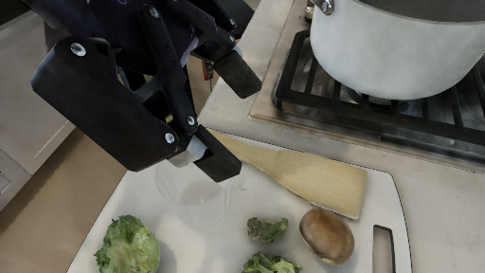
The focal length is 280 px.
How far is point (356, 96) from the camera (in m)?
0.427
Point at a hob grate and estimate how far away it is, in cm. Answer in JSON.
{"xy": [307, 100], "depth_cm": 34.0}
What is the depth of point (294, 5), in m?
0.563
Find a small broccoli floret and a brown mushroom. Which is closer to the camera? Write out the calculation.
Small broccoli floret: pixel (276, 228), depth ≈ 25.5 cm
Brown mushroom: pixel (332, 240), depth ≈ 22.8 cm
Comparison: 22.8 < 25.5
Answer: brown mushroom
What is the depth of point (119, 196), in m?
0.298
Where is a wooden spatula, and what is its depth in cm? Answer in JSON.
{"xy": [328, 180], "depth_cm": 30.5}
